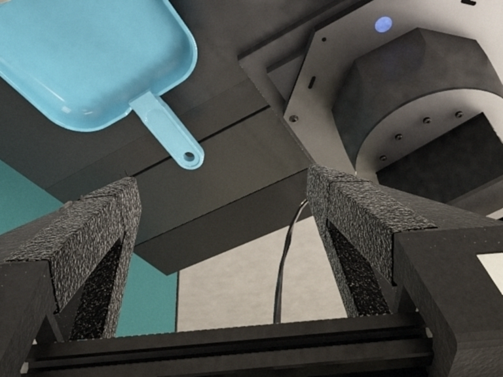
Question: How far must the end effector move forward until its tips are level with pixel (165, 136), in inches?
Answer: 9.5 inches

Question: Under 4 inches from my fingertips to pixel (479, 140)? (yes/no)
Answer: no

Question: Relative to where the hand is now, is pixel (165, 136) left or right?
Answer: left

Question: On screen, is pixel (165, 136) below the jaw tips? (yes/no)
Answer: no

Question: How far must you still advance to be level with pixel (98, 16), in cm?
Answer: 24.3 centimeters

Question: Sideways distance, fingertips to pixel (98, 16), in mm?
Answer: left: 85 millimeters

